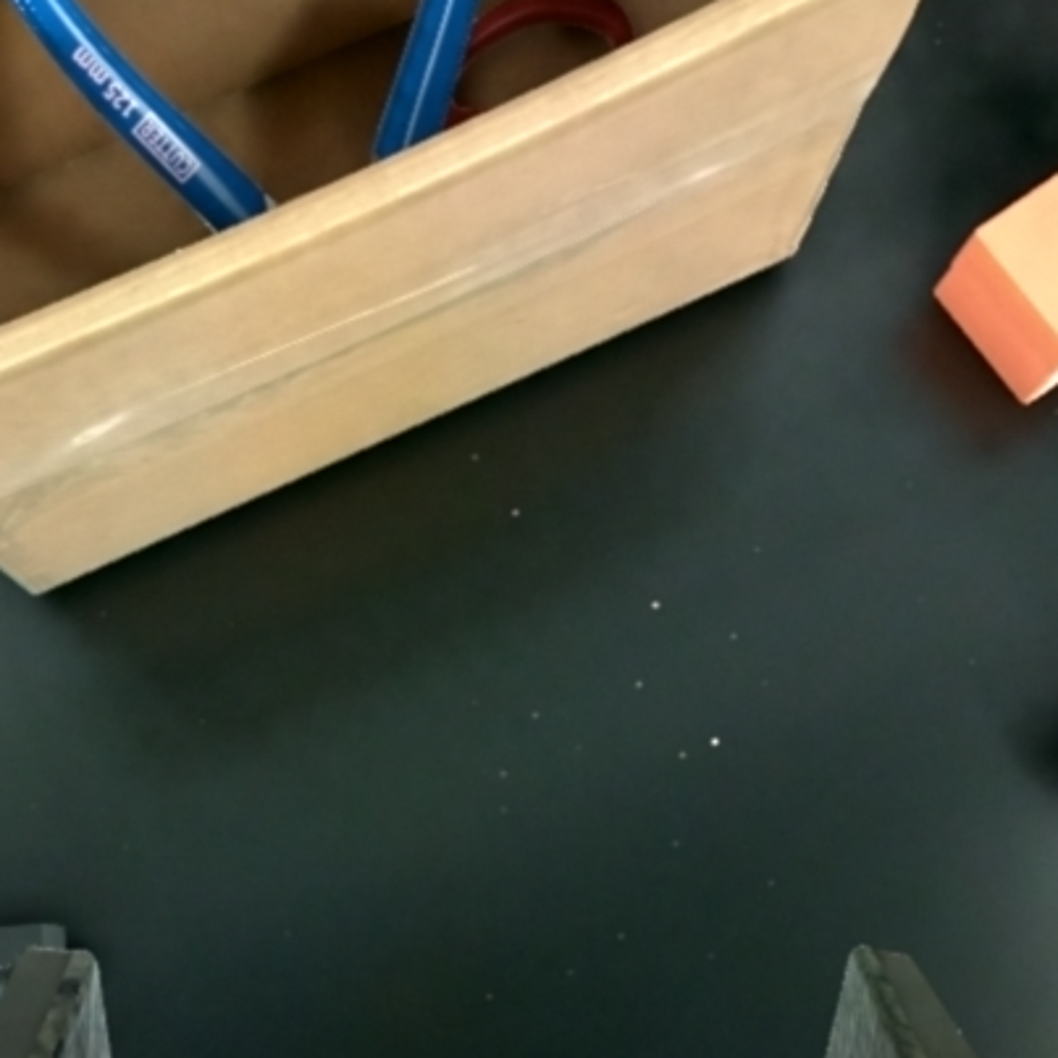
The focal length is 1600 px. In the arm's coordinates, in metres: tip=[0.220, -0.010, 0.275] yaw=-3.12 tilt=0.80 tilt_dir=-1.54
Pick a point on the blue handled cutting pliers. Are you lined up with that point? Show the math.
Blue handled cutting pliers: at (45, 9)
Spot straight below the gripper: (437, 992)
Gap right in the image ≈ -0.074 m
Gap up in the image ≈ 0.182 m
Image right, in the arm's axes = (cos(yaw), sin(yaw)) = (cos(-3.12), sin(-3.12)) = (-1.000, -0.022)
Image up, in the arm's axes = (-sin(yaw), cos(yaw)) = (0.022, -1.000)
Move = gap right × image right + gap up × image up = -0.074 × (-1.000, -0.022) + 0.182 × (0.022, -1.000) = (0.078, -0.180) m
New position = tip + move = (0.220, -0.010) + (0.078, -0.180) = (0.298, -0.190) m
Distance to move = √(0.078² + (-0.180)²) = 0.196 m
Lined up (within 0.02 m)? 0.196 ≥ 0.02, so no
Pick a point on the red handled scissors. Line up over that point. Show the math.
Red handled scissors: at (594, 9)
Spot straight below the gripper: (437, 992)
Gap right in the image ≈ 0.038 m
Gap up in the image ≈ 0.229 m
Image right, in the arm's axes = (cos(yaw), sin(yaw)) = (cos(-3.12), sin(-3.12)) = (-1.000, -0.022)
Image up, in the arm's axes = (-sin(yaw), cos(yaw)) = (0.022, -1.000)
Move = gap right × image right + gap up × image up = 0.038 × (-1.000, -0.022) + 0.229 × (0.022, -1.000) = (-0.033, -0.230) m
New position = tip + move = (0.220, -0.010) + (-0.033, -0.230) = (0.187, -0.240) m
Distance to move = √((-0.033)² + (-0.230)²) = 0.232 m
Lined up before moving (within 0.02 m)? 0.232 ≥ 0.02, so no
